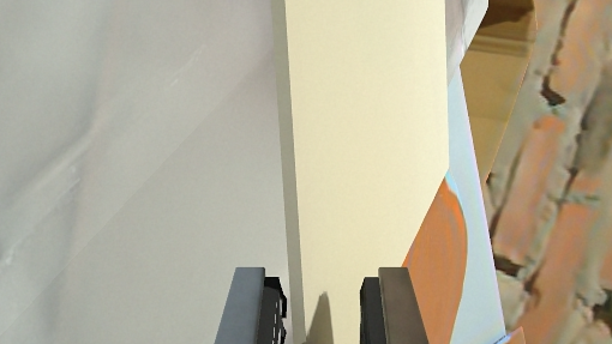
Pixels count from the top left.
Query: Depth reading at pixel (424, 211), in millimeters? Digits only.
Result: 225
Query: Pixel (424, 211) from pixel (275, 317), distance, in millimeters? Digits only.
Result: 128
Query: Tell me how far into the scene pixel (234, 315) sits, measured from the camera. I need it in millimeters. Digits only.
Result: 101
Query: Tell me how far into the scene pixel (275, 317) sits, measured from the camera. I need it in millimeters. Digits only.
Result: 102
